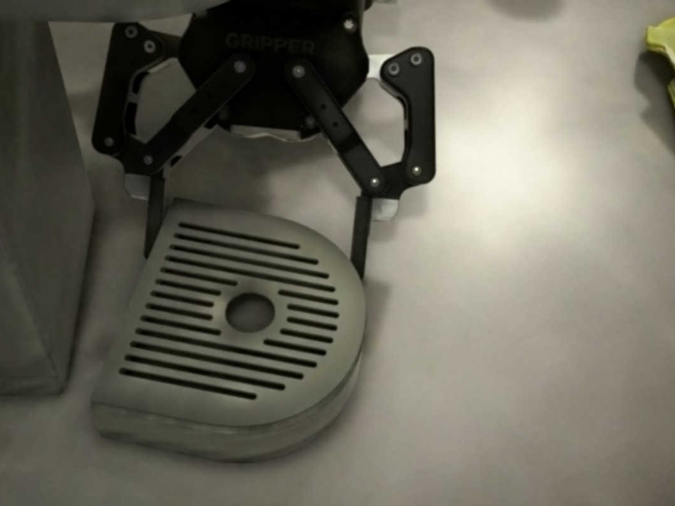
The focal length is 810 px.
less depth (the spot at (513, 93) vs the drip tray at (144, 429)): the drip tray at (144, 429)
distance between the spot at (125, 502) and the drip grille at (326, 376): 9.3 cm
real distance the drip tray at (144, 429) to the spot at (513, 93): 28.9 cm
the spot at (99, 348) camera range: 35.6 cm
